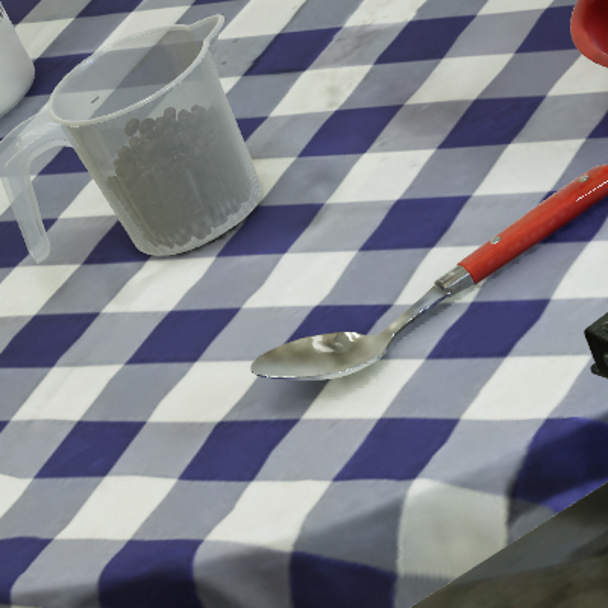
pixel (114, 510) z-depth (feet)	5.2
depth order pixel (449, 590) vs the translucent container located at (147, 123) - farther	translucent container located at (147, 123)
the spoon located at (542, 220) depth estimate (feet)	5.3
